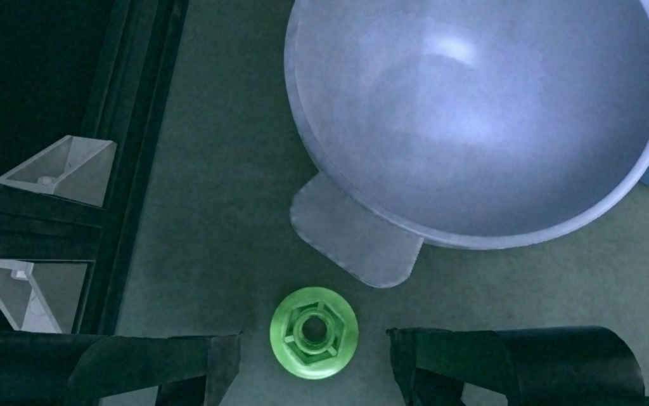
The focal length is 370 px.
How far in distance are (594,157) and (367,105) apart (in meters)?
0.089

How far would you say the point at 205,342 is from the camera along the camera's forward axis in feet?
0.340

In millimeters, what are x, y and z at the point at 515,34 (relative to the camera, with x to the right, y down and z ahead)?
(82, -72, 157)

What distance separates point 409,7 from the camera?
0.159 m

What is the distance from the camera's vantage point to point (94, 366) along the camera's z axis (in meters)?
0.061

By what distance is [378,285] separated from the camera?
104 mm

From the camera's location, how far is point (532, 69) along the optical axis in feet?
0.514

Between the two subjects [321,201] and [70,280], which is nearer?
[321,201]

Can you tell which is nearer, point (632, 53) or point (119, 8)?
point (632, 53)

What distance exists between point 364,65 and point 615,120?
9.7 cm

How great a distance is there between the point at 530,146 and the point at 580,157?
22 mm

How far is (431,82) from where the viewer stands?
16.8 cm

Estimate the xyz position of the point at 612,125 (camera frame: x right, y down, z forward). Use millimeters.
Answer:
(101, -27, 128)

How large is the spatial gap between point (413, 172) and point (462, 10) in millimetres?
74

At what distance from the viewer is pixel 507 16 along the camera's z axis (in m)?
0.155

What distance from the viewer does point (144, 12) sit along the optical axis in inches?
6.21

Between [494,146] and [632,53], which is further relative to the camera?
[494,146]
